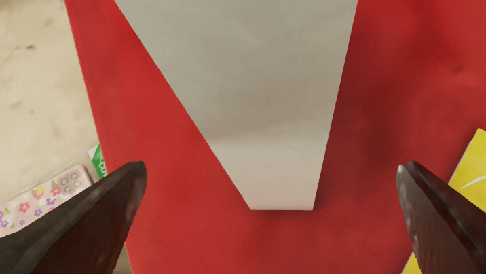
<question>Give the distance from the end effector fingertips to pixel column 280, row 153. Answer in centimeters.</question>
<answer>1.0 cm</answer>
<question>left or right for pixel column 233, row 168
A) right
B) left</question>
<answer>B) left</answer>
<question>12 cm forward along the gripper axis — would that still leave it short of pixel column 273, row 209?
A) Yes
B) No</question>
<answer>B) No</answer>
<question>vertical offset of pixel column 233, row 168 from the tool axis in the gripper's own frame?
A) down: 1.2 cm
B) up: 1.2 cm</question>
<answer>A) down: 1.2 cm</answer>
